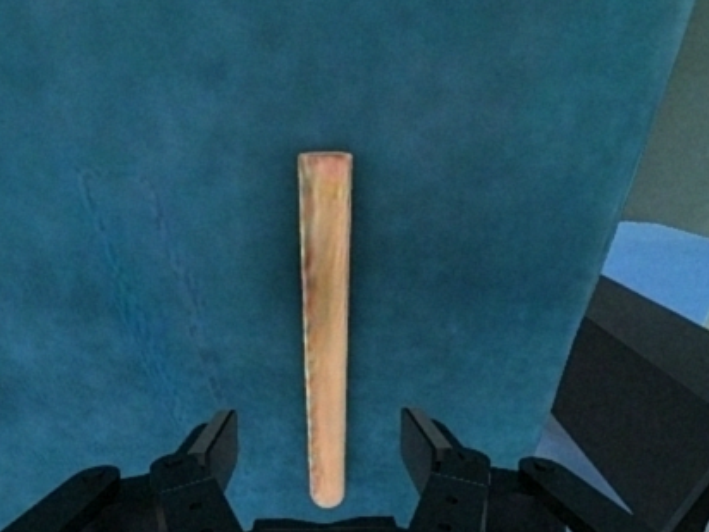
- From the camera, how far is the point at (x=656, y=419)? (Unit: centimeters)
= 35.6
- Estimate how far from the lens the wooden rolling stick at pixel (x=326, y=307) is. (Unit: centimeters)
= 19.6
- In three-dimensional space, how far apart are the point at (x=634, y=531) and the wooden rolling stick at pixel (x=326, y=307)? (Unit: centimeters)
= 14.6
